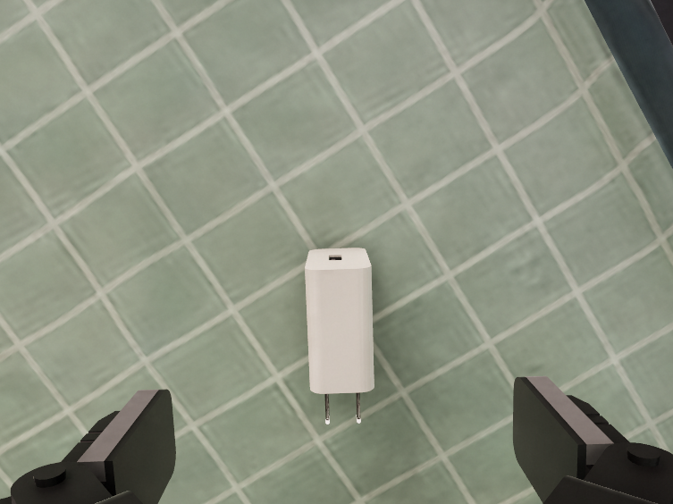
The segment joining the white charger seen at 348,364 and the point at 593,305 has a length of 0.129 m.
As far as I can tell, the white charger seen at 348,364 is 0.221 m from the camera.
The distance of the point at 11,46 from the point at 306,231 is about 0.152 m.
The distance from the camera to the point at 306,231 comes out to 0.264 m.
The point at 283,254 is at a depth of 0.266 m.
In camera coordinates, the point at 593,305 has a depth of 0.271 m.
